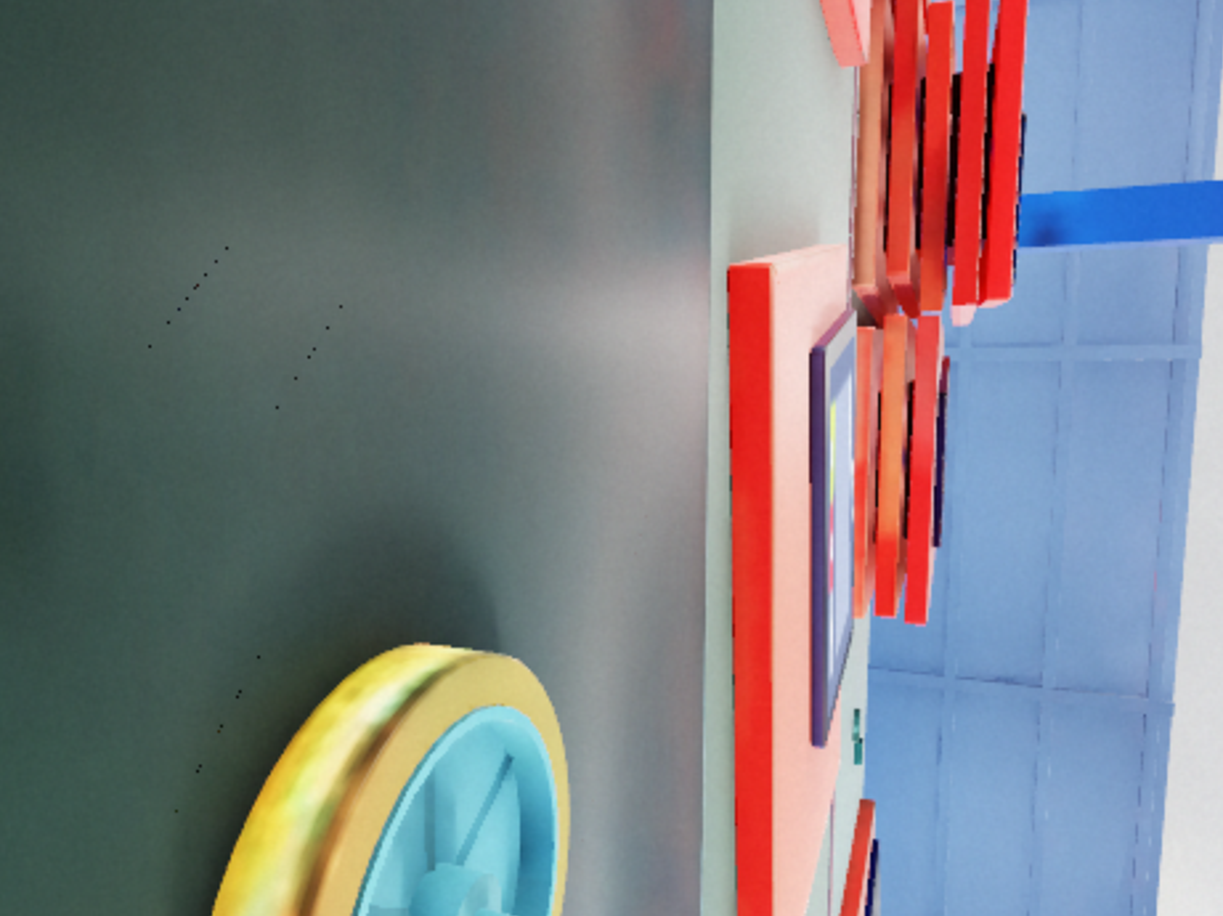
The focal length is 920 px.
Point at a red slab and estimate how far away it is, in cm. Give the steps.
Location: (937, 99)
Edges: (933, 310), (942, 0)
Size in the image = sqrt((942 - 933)^2 + (310 - 0)^2) = 310 px
Real size ≈ 26.6 cm
Distance = focal length * real size / size in the image = 920 * 26.6 / 310 = 78.9 cm
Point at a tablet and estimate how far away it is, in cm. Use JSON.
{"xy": [831, 410], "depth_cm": 52.1}
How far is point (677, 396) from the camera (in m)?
0.339
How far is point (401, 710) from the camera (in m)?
0.146
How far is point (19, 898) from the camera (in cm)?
10.3
